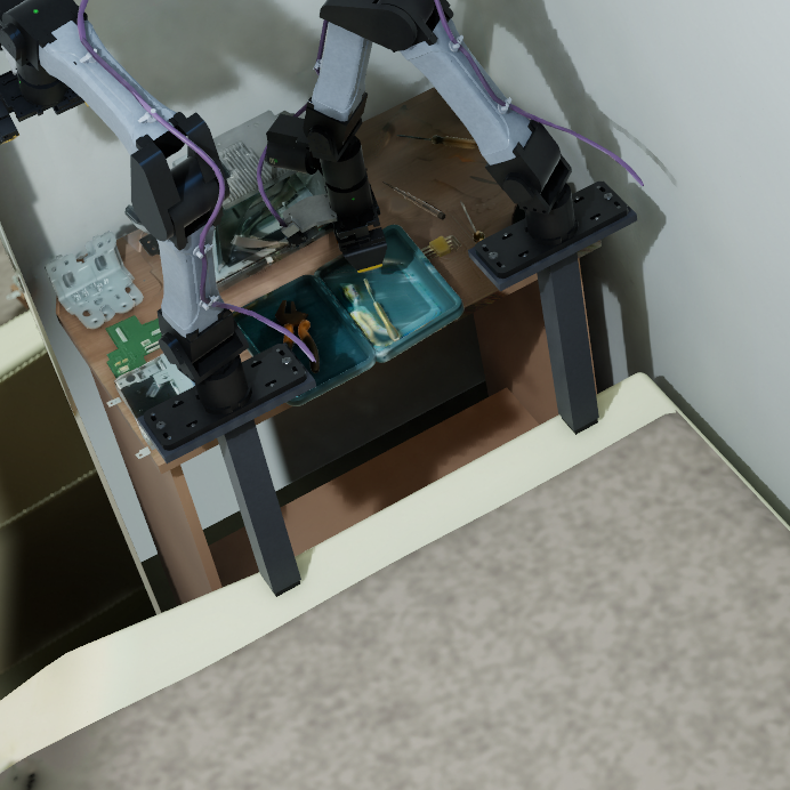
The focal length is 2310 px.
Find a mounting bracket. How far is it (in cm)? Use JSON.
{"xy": [82, 277], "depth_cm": 331.2}
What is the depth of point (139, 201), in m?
2.549
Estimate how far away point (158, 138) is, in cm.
250.6
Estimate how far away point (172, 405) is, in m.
2.856
